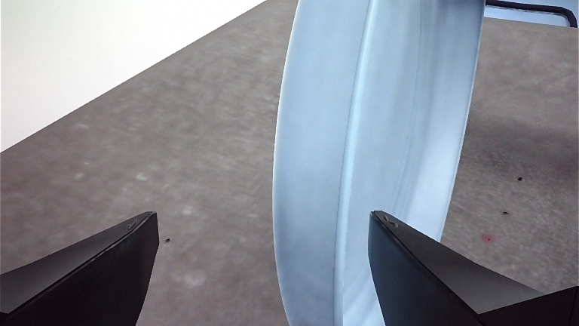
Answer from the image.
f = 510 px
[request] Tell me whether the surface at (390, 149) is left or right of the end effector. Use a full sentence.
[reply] With the gripper as reference, the surface at (390, 149) sits to the right.
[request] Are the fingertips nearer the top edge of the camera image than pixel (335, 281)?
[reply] Yes.
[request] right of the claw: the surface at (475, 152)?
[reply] yes
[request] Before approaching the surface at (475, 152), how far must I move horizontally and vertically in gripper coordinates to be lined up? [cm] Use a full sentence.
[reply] Aligning the claw with the surface at (475, 152) in gripper coordinates takes 19 centimeters to the right and 10 centimeters down.
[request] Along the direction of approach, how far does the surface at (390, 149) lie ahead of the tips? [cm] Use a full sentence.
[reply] The fingertips would come level with the surface at (390, 149) after a forward move of 10 centimeters.
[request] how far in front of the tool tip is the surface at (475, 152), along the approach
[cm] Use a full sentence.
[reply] In the gripper's forward direction, the gap from the tips to the surface at (475, 152) measures 37 centimeters.
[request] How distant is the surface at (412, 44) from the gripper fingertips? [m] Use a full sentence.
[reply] The separation between the fingertips and the surface at (412, 44) measures 0.14 meters.
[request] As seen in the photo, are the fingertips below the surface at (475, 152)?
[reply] Yes.
